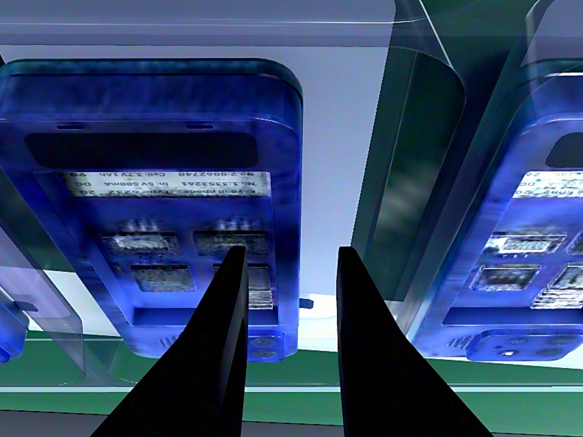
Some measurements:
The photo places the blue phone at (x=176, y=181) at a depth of 5.1 inches.
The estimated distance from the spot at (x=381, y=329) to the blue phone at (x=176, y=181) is 2.0 inches.
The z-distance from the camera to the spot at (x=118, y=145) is 4.3 inches.
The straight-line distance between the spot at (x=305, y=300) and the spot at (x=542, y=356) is 3.1 inches.
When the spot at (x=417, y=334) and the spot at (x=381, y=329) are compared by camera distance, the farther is the spot at (x=417, y=334).
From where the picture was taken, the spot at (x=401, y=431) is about 3.4 inches away.
